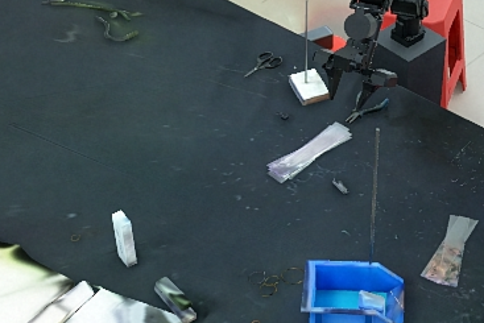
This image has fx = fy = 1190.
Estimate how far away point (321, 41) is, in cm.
346.3
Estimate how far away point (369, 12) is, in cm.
252.8
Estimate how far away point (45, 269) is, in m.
2.434
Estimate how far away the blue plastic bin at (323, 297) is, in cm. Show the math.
Real span ≈ 20.7 cm
Opposite edges: (302, 297), (403, 302)
Span in pixels = sqrt((403 - 302)^2 + (302 - 297)^2) = 101 px
Distance from the camera = focal length * real span / span in pixels = 1190 * 20.7 / 101 = 243.9 cm
